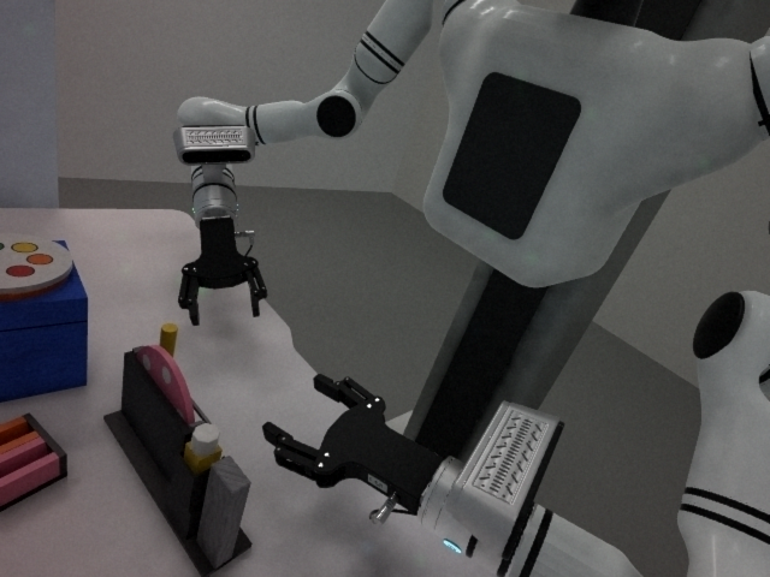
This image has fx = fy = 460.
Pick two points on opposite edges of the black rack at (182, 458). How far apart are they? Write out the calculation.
Physical size ≈ 20.0 cm
Edge pixels: (124, 365), (241, 553)
Apparent size = √((241 − 124)² + (553 − 365)²) = 221 px
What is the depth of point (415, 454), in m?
0.37
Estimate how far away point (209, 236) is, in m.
0.59
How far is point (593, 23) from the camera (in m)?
0.43
